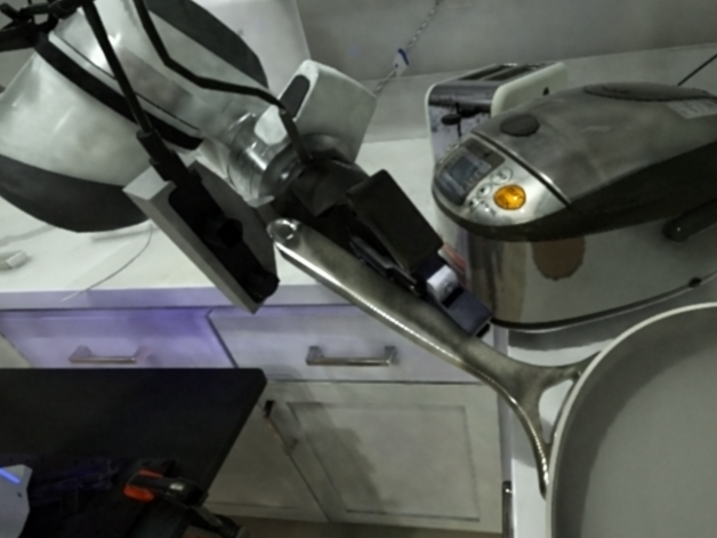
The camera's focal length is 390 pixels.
Operator: Okay, the rice cooker at (538, 186) versus the spot at (499, 328): which one's closer to the camera?
Robot: The nearer one is the rice cooker at (538, 186).
Operator: What's the distance to the spot at (386, 305) from the camera position, in inches?
Robot: Depth: 9.4 inches.
Operator: If you measured straight from the spot at (499, 328) to the rice cooker at (538, 186) with a ruler, what would you get, in inches?
Robot: Approximately 13.6 inches.
Operator: Estimate how far from the lens the spot at (525, 292) is. (in inches)
Robot: The depth is 12.9 inches.
Operator: closer to camera: the spot at (357, 284) or the spot at (91, 146)?
Robot: The spot at (357, 284), it seems.
Operator: I want the one farther from the camera, the spot at (340, 376) or the spot at (421, 95).
Robot: The spot at (421, 95) is further away.
Operator: How far is the spot at (340, 376) from the spot at (91, 146), in inches?
Robot: The distance is about 20.9 inches.
Operator: Distance between the spot at (525, 292) and the spot at (357, 284) please
(in inches)
Robot: Around 6.7 inches, point to point.
